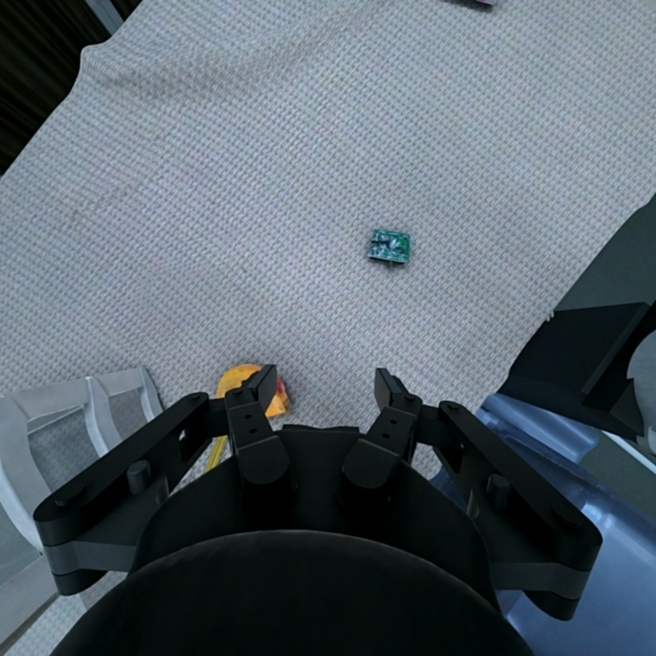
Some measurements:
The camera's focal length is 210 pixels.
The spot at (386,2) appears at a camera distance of 29 cm.
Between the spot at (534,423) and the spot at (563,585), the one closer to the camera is the spot at (563,585).
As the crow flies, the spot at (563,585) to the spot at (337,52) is 50 cm.
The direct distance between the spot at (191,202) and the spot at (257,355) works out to 23 cm.
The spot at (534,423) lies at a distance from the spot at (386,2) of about 94 cm.
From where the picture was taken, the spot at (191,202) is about 29 cm away.
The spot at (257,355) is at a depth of 28 cm.
